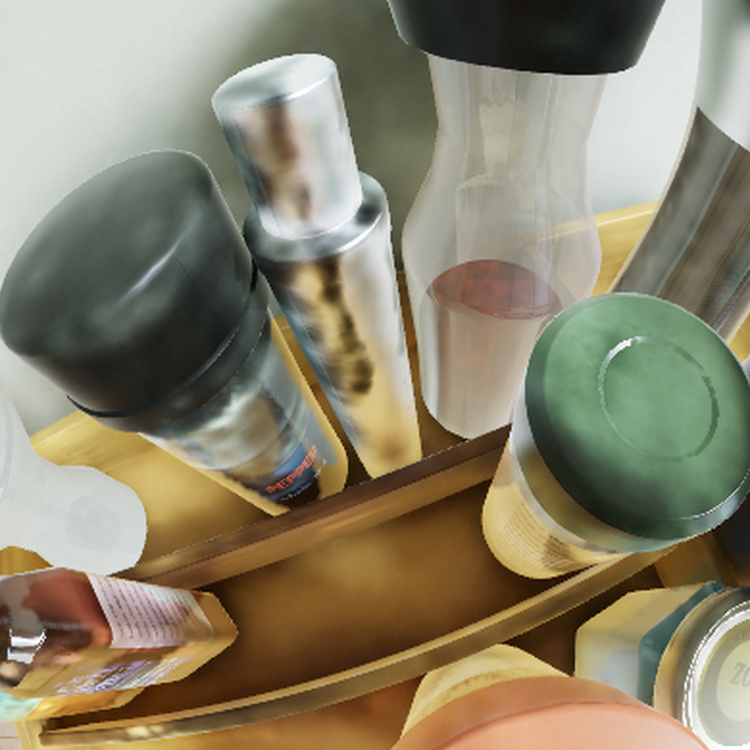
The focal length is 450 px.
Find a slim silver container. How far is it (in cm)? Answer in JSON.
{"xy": [304, 145], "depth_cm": 4.9}
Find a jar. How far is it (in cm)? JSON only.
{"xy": [125, 289], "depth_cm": 5.2}
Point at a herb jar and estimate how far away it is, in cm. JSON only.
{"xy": [650, 458], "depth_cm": 6.2}
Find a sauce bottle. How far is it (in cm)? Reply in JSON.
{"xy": [133, 631], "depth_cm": 9.2}
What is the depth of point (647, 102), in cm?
12.8
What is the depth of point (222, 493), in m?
0.18
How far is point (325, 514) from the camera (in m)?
0.14
